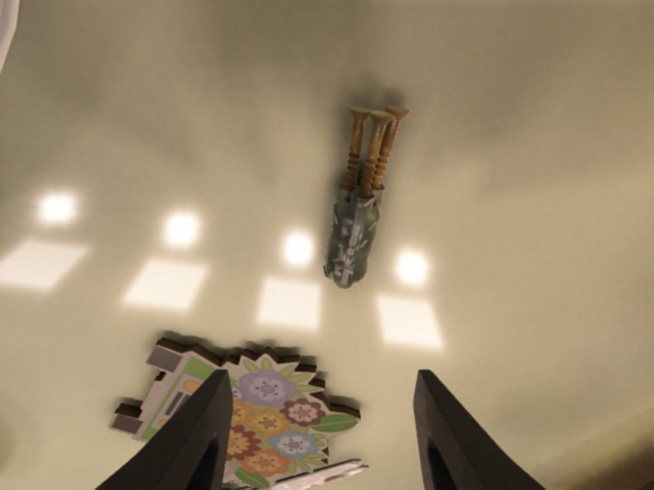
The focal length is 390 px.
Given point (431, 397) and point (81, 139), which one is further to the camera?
point (81, 139)

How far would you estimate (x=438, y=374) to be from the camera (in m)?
0.190

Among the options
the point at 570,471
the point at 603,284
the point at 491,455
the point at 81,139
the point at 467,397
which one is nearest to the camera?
the point at 491,455

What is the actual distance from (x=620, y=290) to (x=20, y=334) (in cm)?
26.1

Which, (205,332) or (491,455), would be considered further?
(205,332)

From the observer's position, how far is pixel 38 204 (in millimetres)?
144

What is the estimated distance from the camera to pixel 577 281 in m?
0.161

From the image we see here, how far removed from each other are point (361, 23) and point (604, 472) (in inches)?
10.99

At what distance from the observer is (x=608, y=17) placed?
0.368 feet

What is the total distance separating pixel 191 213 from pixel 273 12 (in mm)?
73

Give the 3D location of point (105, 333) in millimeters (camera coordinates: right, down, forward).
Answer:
(-100, 40, 177)

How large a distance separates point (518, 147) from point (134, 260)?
0.148 m

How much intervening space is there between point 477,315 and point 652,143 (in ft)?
0.286

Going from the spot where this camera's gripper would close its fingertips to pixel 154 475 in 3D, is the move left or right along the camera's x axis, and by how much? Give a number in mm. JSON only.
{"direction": "left", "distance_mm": 27}

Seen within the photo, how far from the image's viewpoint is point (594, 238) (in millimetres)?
150

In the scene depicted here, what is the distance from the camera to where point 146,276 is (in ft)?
0.527

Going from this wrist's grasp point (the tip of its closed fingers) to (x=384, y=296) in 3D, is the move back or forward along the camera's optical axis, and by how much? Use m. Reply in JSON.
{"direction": "forward", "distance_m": 0.060}

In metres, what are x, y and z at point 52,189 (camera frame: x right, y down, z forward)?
(-0.098, -0.020, 0.141)

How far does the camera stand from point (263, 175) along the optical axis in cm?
13.7

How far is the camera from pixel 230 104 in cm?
12.5

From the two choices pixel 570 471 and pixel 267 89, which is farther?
pixel 570 471

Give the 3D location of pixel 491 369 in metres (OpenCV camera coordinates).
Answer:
(0.078, 0.059, 0.188)

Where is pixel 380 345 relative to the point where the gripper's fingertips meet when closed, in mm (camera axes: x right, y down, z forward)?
(26, 9, 75)

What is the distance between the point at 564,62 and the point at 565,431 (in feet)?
0.628

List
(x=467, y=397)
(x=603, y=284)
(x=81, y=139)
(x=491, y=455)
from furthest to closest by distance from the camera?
(x=467, y=397) > (x=603, y=284) > (x=81, y=139) > (x=491, y=455)

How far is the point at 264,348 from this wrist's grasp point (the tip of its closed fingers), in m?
0.082

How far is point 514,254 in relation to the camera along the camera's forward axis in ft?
0.506
